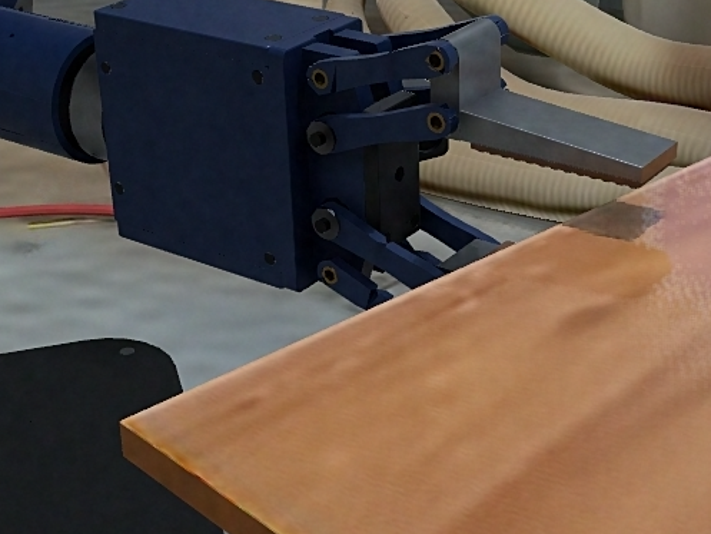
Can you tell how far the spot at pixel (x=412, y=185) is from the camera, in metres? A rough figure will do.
0.45
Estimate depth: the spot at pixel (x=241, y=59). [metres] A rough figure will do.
0.44
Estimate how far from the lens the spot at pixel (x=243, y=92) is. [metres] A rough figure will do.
0.44
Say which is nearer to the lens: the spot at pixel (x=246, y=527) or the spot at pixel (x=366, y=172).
spot at pixel (x=246, y=527)
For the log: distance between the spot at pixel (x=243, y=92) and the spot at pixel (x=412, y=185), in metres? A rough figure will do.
0.06
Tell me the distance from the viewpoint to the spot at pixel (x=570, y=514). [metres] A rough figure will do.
0.28
